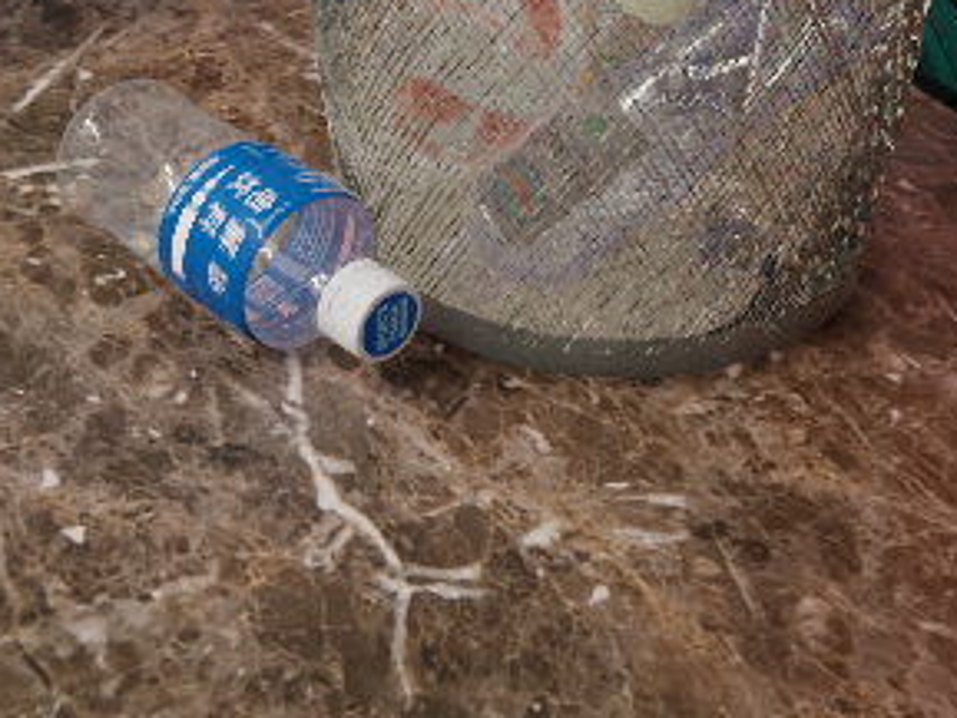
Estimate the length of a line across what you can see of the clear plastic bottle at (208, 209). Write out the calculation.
True size ≈ 6.0 cm
Opposite edges: (162, 275), (258, 138)
Size in the image = √((258 − 162)² + (275 − 138)²) = 167 px
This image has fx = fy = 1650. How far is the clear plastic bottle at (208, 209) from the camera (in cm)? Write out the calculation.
Depth = focal length × true size ÷ size in the image = 1650 × 6.0 ÷ 167 = 59.3 cm
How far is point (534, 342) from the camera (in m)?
0.60
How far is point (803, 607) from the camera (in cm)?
51.4
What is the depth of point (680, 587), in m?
0.52
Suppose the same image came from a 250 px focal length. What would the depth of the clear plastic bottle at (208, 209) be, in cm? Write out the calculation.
Depth = focal length × true size ÷ size in the image = 250 × 6.0 ÷ 167 = 9.0 cm
